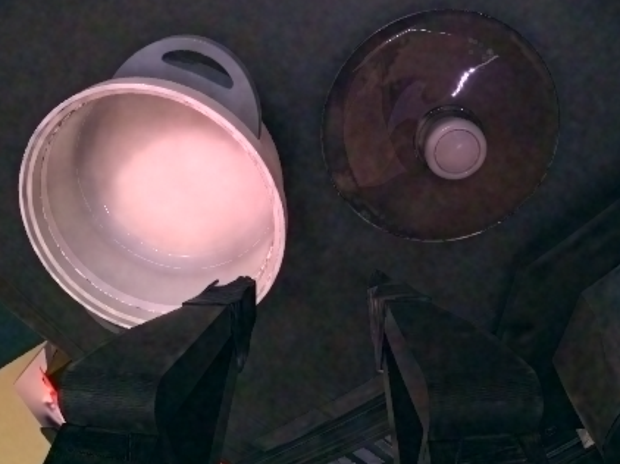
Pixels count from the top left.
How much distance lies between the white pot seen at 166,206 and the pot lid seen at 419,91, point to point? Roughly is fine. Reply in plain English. Best guess: 14 cm.
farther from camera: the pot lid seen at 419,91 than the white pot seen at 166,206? No
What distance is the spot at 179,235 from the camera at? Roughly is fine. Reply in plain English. The depth is 25 cm.
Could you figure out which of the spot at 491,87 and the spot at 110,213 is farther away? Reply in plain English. The spot at 110,213 is the more distant one.
